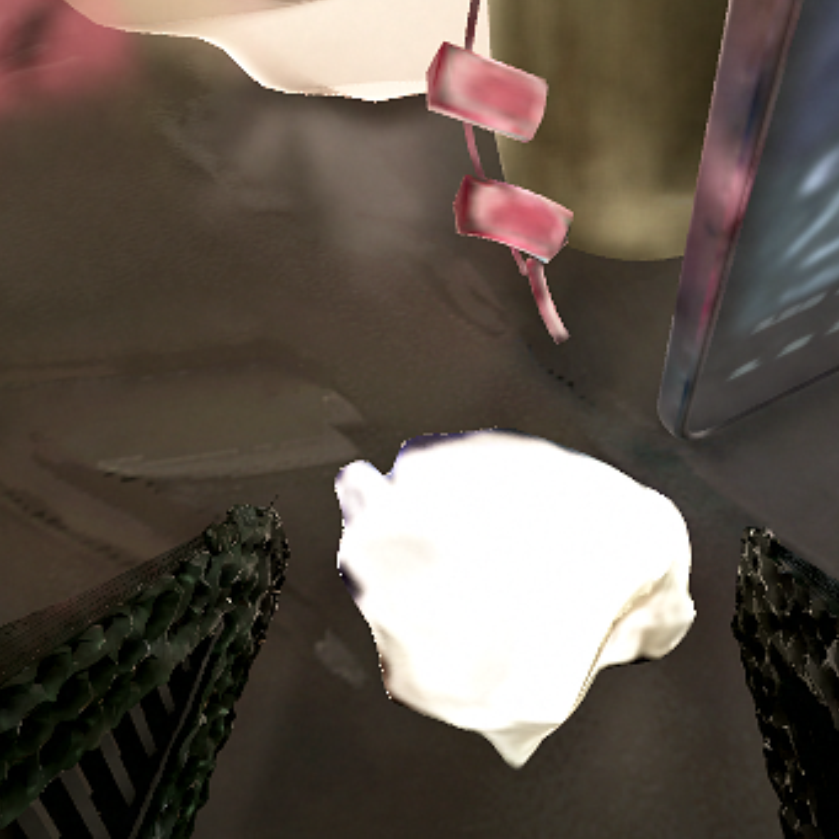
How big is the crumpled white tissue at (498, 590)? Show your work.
Real size ≈ 5.9 cm
Edges: (374, 639), (681, 518)
Apparent size = √((681 − 374)² + (639 − 518)²) = 330 px
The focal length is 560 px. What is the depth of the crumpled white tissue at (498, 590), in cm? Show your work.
Distance = focal length × real size ÷ apparent size = 560 × 5.9 ÷ 330 = 10.0 cm
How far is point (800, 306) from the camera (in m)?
0.10
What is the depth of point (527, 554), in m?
0.09
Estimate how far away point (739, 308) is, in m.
0.09
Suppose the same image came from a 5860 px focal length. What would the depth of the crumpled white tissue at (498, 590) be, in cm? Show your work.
Distance = focal length × real size ÷ apparent size = 5860 × 5.9 ÷ 330 = 104.8 cm
